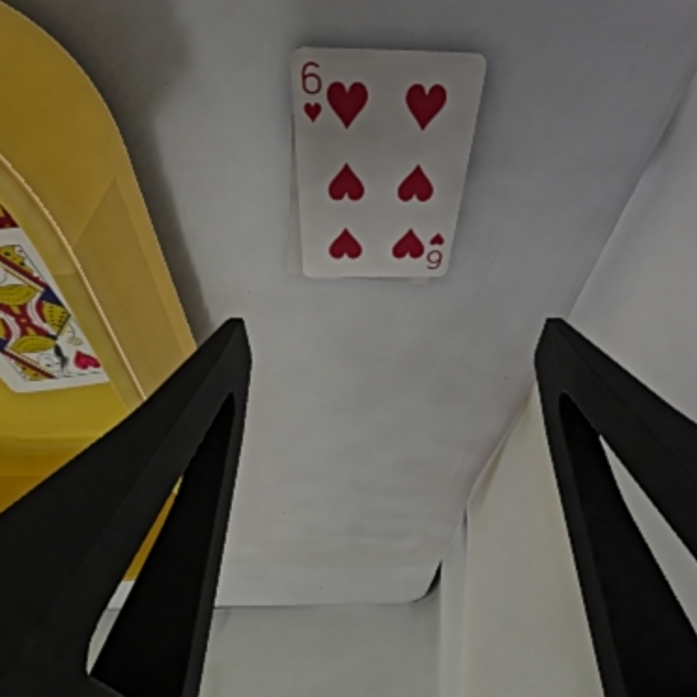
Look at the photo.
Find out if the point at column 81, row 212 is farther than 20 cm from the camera No.
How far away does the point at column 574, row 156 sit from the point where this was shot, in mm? About 147 mm.
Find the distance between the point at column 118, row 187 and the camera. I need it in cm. About 13.2 cm.
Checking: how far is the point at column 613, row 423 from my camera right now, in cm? About 7.7 cm.
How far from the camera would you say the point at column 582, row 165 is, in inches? About 5.9 in.
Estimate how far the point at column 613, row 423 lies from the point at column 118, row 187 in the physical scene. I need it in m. About 0.131 m.
